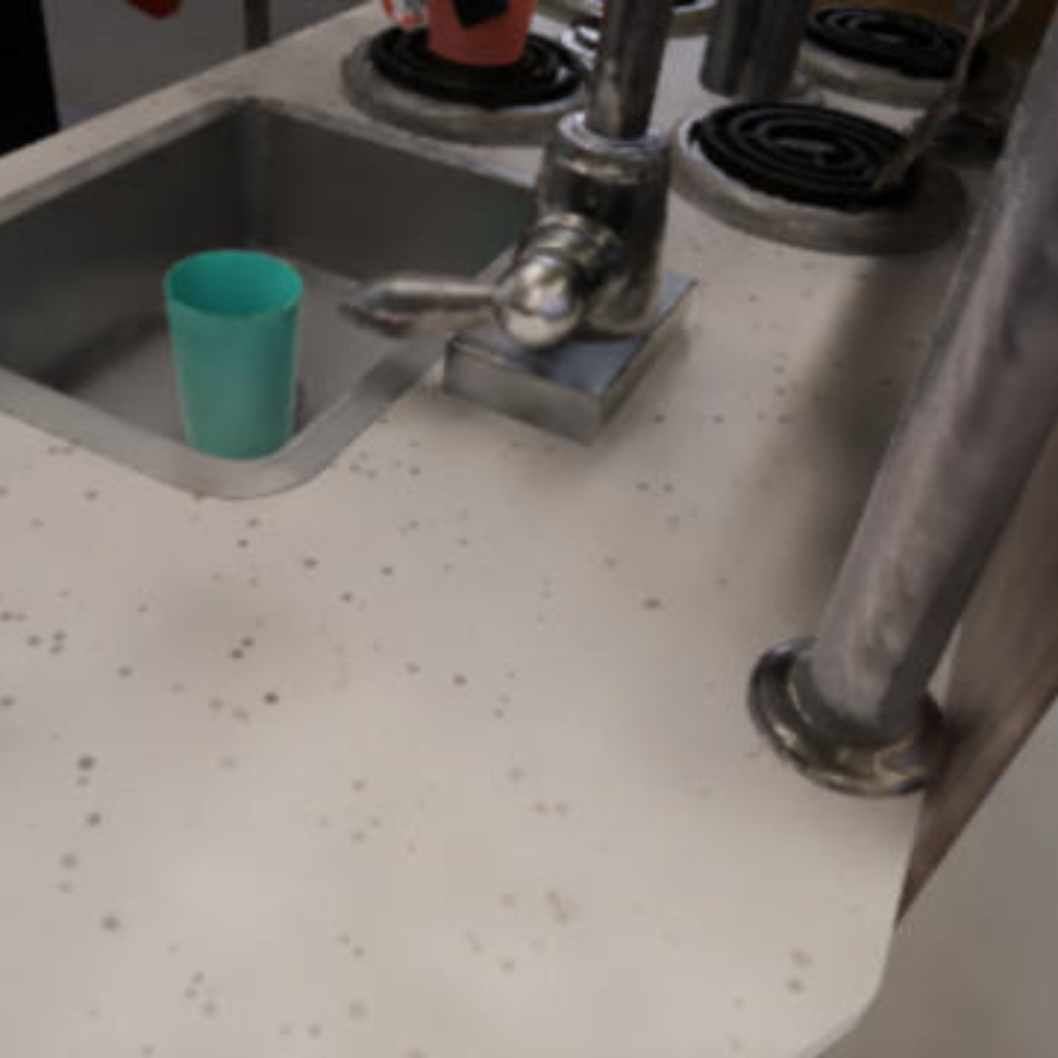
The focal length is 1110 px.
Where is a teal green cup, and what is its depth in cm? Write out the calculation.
Position in the image: (257, 368)
Endpoints: (173, 355), (296, 355)
Apparent size = 296 - 173 = 123 px
True size ≈ 4.2 cm
Depth = focal length * true size / apparent size = 1110 * 4.2 / 123 = 37.9 cm
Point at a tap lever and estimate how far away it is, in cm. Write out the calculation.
Position in the image: (412, 301)
Endpoints: (376, 334), (606, 270)
Apparent size = sqrt((606 - 376)^2 + (334 - 270)^2) = 239 px
True size ≈ 6.9 cm
Depth = focal length * true size / apparent size = 1110 * 6.9 / 239 = 32.0 cm
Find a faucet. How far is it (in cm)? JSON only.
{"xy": [633, 95], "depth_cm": 30.6}
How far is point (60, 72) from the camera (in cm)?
201.8
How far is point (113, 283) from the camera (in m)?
0.46
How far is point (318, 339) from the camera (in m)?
0.49
